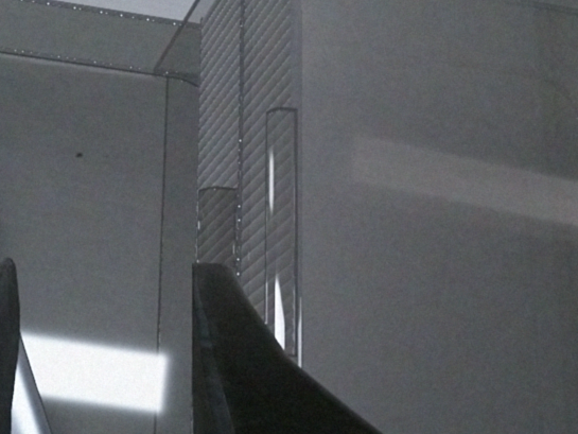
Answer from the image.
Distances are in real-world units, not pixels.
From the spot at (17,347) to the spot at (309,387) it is 5.7 cm.
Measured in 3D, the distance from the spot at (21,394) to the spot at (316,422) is 38.4 cm.
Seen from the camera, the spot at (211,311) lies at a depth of 12.1 cm.
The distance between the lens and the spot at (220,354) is 10.8 cm.
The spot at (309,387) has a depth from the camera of 10.0 cm.
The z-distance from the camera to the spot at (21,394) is 46.2 cm.
